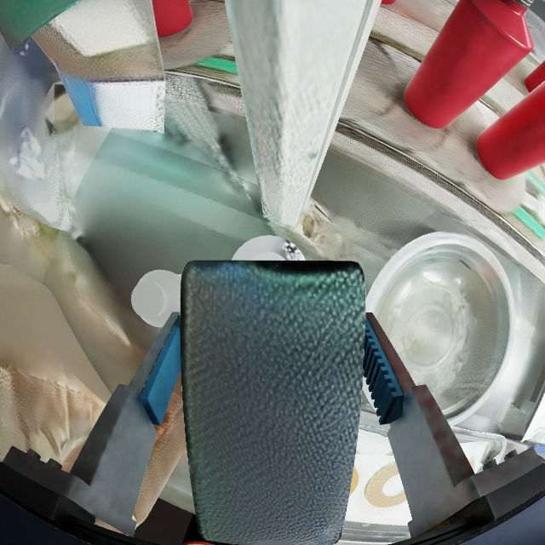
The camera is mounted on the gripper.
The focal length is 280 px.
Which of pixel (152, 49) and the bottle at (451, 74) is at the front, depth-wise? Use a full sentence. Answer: When pixel (152, 49) and the bottle at (451, 74) are compared by distance to the camera, the closer is pixel (152, 49).
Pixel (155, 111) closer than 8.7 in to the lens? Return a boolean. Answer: true
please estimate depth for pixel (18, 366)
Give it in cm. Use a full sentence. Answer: Seen from the camera, pixel (18, 366) lies at a depth of 17.8 cm.
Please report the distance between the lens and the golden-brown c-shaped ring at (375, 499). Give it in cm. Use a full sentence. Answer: In this image, the depth of the golden-brown c-shaped ring at (375, 499) is roughly 25.1 cm.
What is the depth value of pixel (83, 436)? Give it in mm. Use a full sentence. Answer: The camera is separated from pixel (83, 436) by 225 mm.
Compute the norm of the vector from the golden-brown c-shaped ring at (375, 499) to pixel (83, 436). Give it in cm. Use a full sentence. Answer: Between the golden-brown c-shaped ring at (375, 499) and pixel (83, 436), the distance is 36.7 cm.
